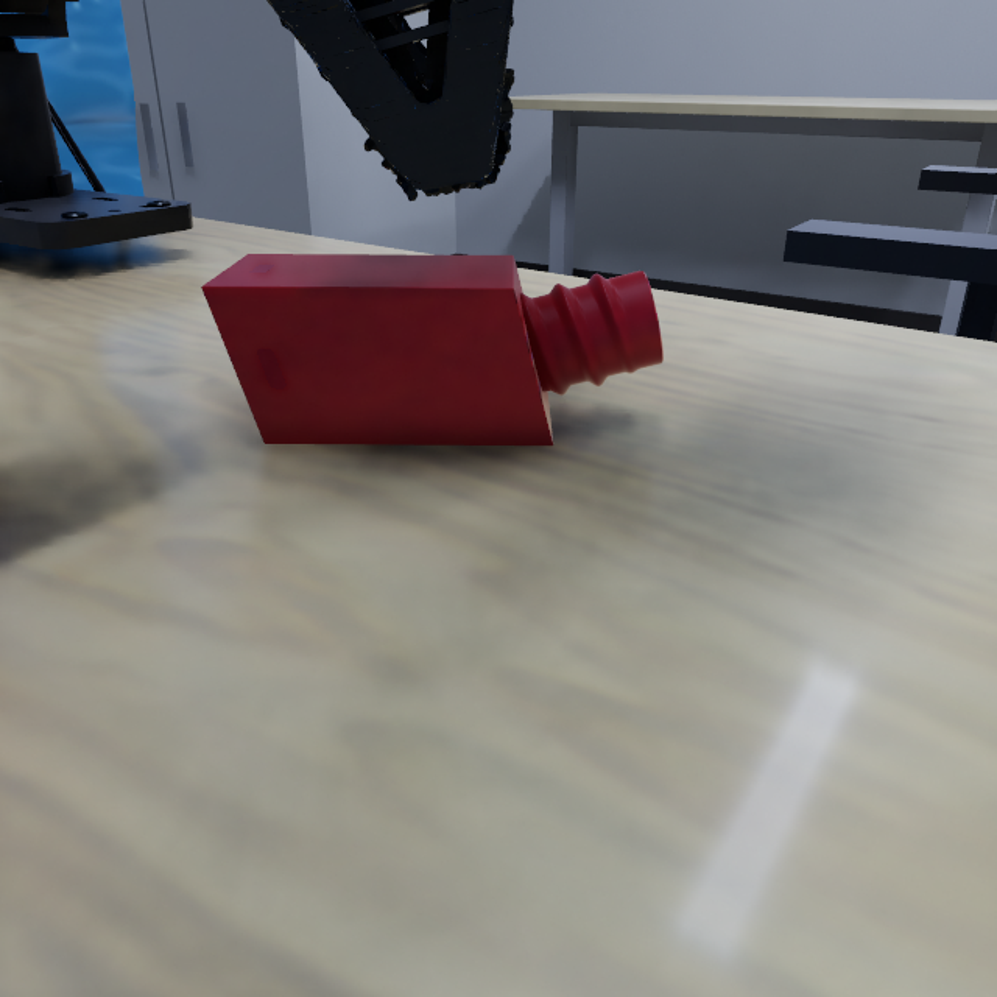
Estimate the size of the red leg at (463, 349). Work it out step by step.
True size: about 9.2 cm
Opposite edges: (226, 349), (663, 349)
Apparent size = 663 - 226 = 437 px
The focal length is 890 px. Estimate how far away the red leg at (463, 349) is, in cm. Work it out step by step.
Distance from the camera = focal length * true size / apparent size = 890 * 9.2 / 437 = 18.7 cm
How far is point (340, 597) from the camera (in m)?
0.137
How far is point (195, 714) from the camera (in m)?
0.112
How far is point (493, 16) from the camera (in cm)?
14.3
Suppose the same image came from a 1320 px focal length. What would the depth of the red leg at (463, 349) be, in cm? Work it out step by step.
Distance from the camera = focal length * true size / apparent size = 1320 * 9.2 / 437 = 27.8 cm
